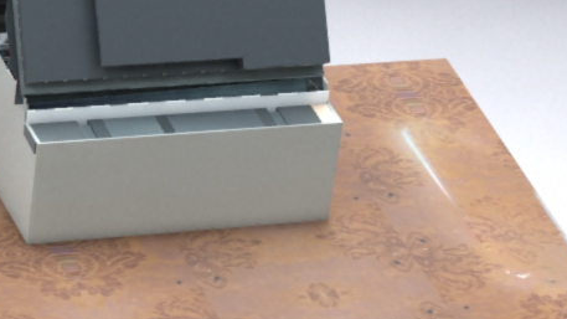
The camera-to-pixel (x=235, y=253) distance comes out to 15 ft.
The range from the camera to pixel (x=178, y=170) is 14 ft.
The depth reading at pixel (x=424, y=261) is 15 ft.
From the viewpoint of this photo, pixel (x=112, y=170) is 14 ft away.
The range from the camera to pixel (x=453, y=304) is 14 ft.
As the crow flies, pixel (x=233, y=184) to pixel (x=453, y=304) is 1 ft.
